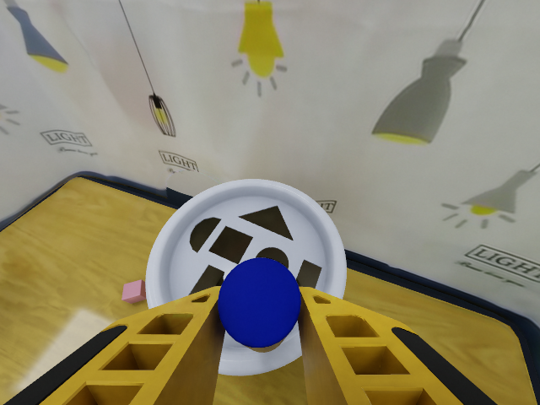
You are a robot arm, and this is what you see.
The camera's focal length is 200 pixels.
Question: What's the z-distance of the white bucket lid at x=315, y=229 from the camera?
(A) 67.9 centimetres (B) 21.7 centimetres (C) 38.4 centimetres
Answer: B

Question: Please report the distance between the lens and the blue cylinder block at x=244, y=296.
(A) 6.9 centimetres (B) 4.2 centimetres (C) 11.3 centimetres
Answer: A

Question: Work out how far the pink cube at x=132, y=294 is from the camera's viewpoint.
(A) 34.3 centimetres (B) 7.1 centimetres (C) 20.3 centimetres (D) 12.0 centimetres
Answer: A

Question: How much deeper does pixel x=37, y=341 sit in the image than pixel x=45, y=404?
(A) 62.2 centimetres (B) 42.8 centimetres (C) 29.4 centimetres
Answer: C

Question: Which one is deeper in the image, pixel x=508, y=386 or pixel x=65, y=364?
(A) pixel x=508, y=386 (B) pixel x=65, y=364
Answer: A

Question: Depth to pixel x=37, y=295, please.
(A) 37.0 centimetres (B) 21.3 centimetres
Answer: A

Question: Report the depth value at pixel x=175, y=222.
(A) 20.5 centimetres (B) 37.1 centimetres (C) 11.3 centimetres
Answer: A

